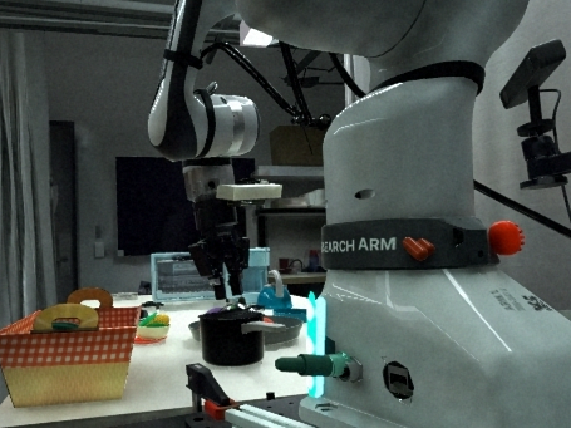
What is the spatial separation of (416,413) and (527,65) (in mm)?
554

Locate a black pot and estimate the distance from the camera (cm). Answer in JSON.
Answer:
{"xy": [249, 348], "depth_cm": 75.4}

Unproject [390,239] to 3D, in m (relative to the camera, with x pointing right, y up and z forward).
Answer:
(0.067, -0.018, 0.327)

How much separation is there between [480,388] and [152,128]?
1.847 feet

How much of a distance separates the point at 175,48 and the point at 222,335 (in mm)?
442

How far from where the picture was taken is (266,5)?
0.338 metres

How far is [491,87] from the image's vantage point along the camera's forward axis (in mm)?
1762

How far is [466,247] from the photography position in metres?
0.318

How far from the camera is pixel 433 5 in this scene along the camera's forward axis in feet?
1.213

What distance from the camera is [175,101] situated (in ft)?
2.148

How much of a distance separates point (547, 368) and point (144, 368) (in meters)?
0.639

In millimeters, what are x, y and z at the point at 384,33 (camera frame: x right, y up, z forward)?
(69, 135, 375)

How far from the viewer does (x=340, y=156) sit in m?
0.360

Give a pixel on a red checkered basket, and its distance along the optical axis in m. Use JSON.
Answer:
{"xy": [29, 378], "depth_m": 0.539}

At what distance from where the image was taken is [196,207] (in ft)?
2.611

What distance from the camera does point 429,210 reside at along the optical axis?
33.5cm
